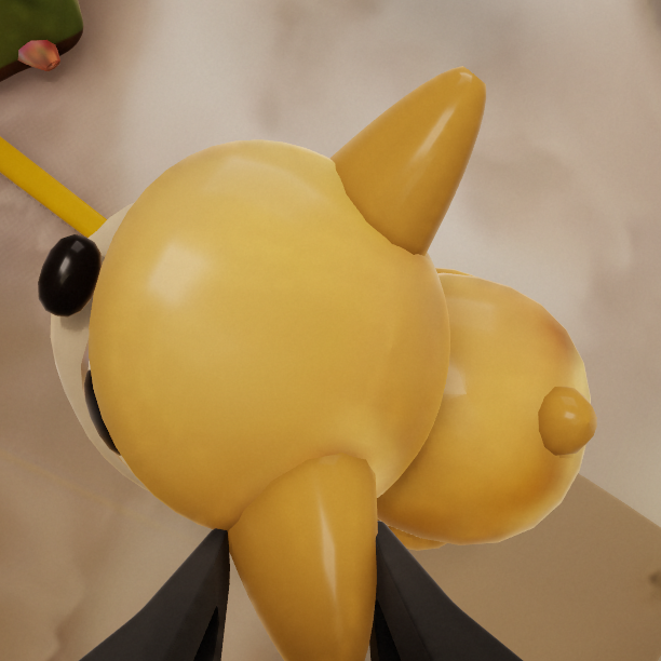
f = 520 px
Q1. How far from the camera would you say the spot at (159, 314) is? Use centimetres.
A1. Looks like 9.0 centimetres.

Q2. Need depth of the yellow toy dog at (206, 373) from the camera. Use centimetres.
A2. Depth: 9.1 centimetres.

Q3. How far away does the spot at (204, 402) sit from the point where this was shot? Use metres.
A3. Its depth is about 0.091 metres.

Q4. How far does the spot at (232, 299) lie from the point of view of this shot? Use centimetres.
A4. 9.3 centimetres.

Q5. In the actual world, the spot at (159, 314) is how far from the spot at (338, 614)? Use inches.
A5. About 2.3 inches.

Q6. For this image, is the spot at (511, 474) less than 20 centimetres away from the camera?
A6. yes

